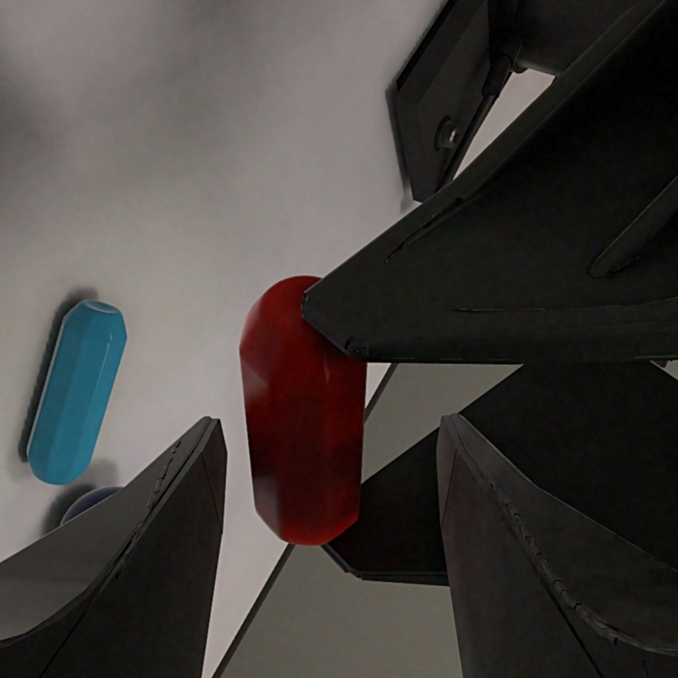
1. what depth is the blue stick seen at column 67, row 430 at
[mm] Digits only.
245
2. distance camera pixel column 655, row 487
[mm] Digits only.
161
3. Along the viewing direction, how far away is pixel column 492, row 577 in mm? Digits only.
105
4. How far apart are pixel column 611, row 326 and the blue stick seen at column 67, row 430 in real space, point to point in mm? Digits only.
177
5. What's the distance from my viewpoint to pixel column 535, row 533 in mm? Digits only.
93
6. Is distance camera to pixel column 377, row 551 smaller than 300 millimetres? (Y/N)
Y.
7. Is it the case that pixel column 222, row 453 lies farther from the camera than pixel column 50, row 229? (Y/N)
N.
